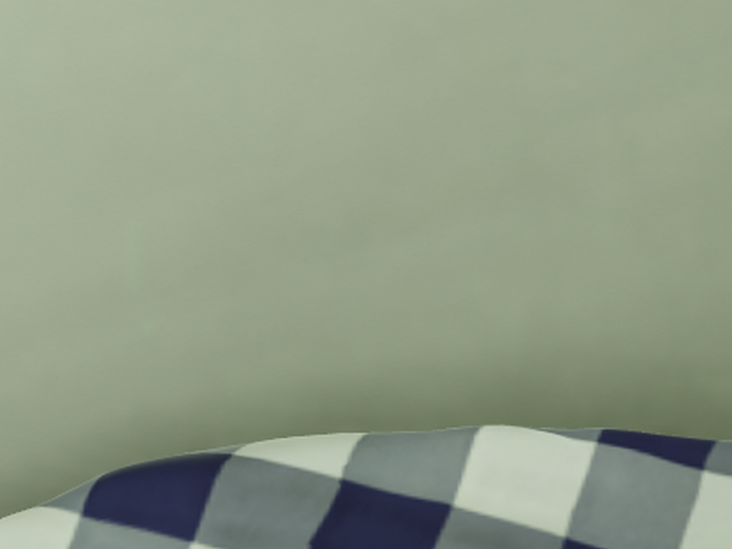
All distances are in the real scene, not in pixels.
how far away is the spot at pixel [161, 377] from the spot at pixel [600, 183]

0.20m.

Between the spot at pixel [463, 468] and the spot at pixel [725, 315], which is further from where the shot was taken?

The spot at pixel [725, 315].

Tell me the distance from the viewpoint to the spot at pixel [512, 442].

1.53m.

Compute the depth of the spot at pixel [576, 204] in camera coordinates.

1.68m.

